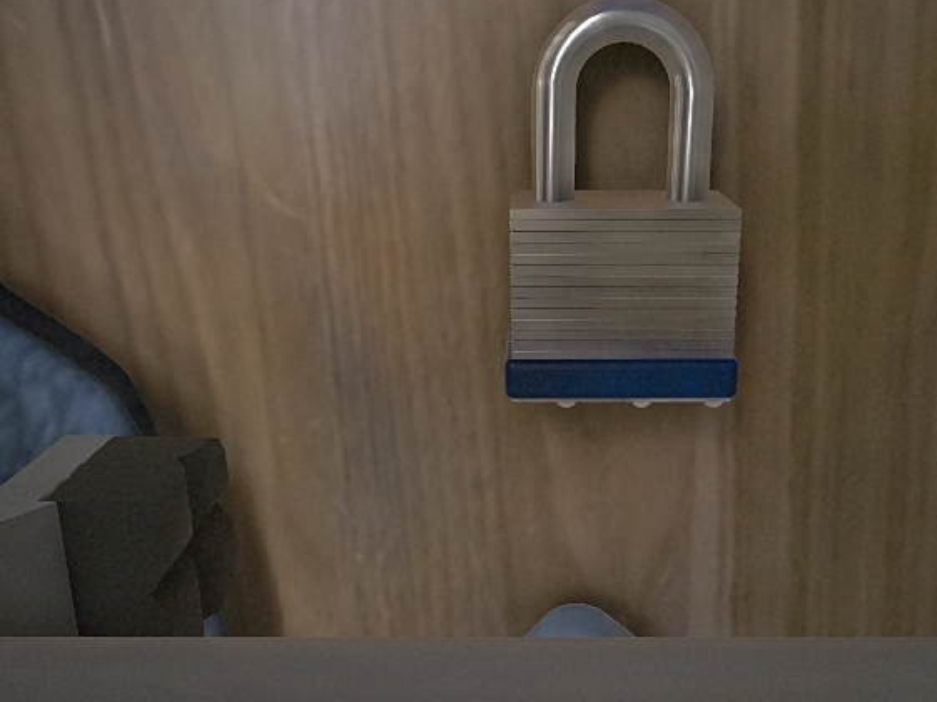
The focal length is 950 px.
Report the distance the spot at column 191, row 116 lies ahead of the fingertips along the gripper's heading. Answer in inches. 4.0in
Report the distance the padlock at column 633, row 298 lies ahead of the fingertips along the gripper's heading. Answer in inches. 3.1in
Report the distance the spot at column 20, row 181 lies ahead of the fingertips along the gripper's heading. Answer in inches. 4.0in
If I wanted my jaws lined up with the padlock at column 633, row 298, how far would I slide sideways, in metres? 0.011m right
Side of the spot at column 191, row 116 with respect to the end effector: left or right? Left
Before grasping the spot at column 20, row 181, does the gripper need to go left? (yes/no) Yes
